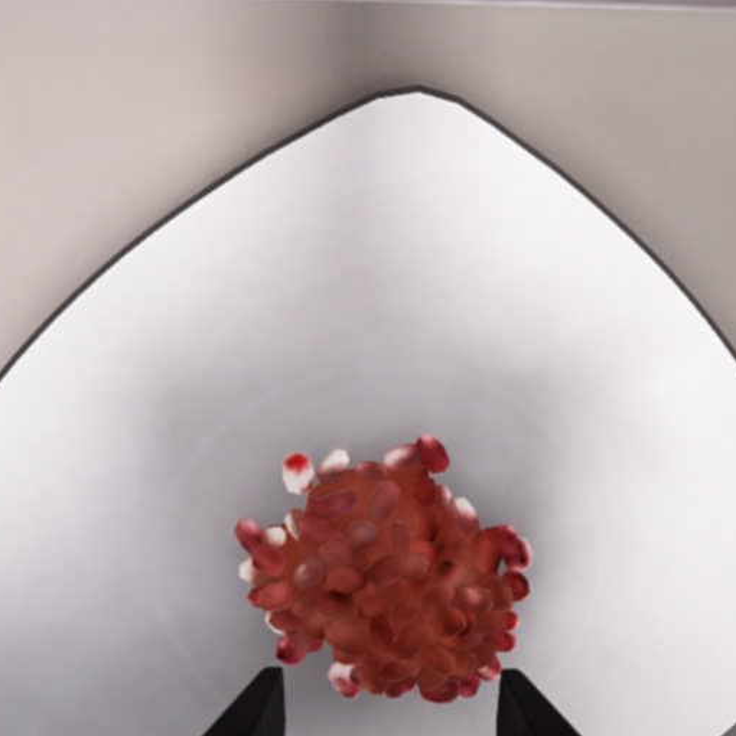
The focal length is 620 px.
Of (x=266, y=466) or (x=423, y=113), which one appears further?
(x=266, y=466)

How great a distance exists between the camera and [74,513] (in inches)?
5.53

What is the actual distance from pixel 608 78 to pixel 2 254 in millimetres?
132

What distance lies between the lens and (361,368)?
0.450 ft

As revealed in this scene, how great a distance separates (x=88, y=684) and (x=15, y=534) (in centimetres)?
4.4

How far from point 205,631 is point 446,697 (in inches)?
2.49

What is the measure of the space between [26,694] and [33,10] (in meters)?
0.148

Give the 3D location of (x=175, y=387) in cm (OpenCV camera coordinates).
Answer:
(-4.1, 0.4, 13.4)

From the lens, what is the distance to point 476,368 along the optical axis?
137 millimetres

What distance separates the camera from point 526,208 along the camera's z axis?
0.119m

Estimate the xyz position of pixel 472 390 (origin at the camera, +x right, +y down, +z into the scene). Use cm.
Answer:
(2.4, 0.5, 13.9)

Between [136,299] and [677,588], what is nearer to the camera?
[136,299]

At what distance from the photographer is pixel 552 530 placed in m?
0.150

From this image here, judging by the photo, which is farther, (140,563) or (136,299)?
(140,563)

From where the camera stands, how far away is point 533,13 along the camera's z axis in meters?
0.125

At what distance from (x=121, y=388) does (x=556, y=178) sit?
0.096 meters

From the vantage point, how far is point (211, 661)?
0.157m

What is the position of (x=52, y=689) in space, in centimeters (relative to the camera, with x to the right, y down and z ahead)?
(-7.5, 7.7, 14.9)

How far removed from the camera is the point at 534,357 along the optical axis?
135mm

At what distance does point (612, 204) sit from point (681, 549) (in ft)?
0.281

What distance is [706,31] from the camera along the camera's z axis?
12.7 centimetres
